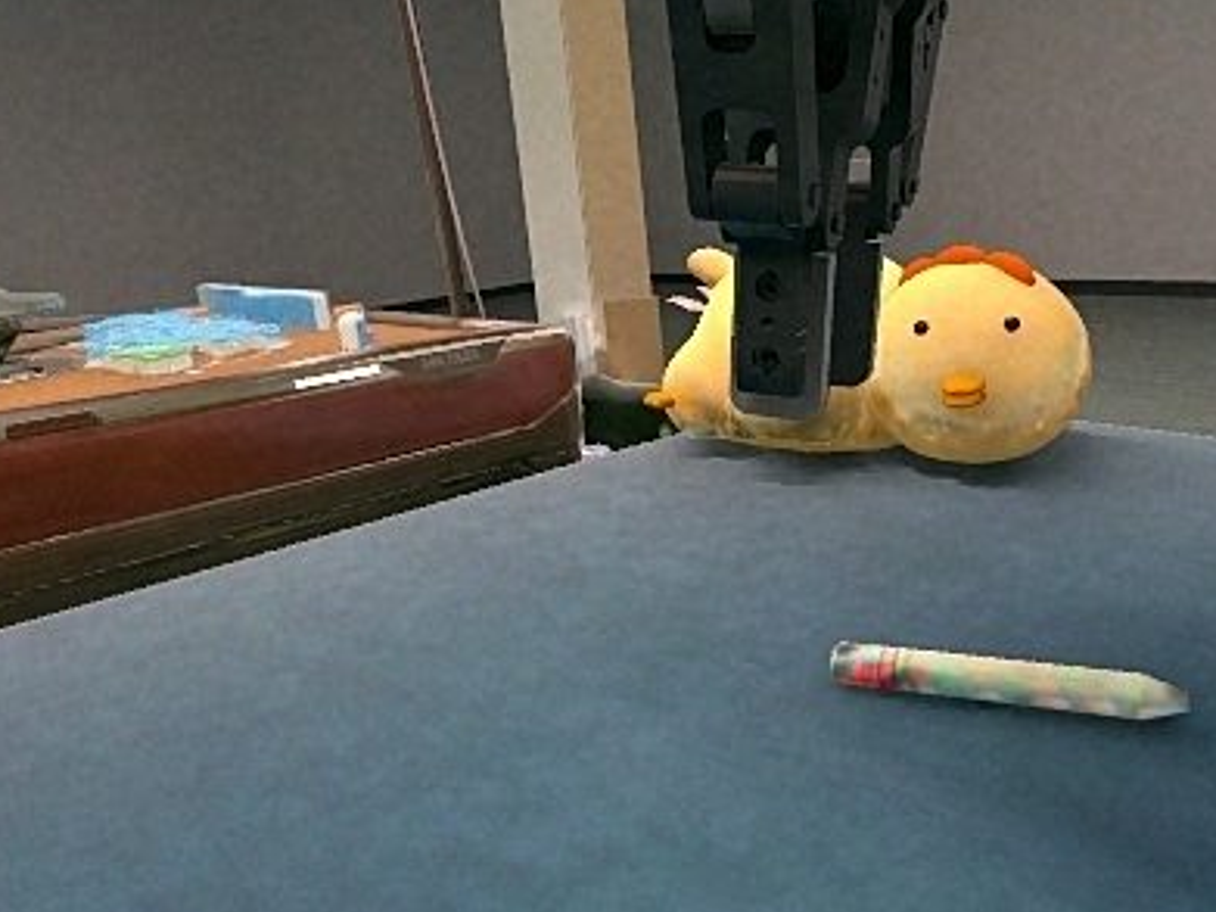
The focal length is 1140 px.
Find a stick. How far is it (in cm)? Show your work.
Location: (909, 667)
Endpoints: (830, 663), (1190, 702)
Apparent size = √((1190 − 830)² + (702 − 663)²) = 362 px
Actual size ≈ 9.2 cm
Depth = focal length × actual size / apparent size = 1140 × 9.2 / 362 = 29.0 cm
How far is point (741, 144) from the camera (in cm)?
24.6
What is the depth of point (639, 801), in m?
0.28
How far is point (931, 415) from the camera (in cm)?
50.2
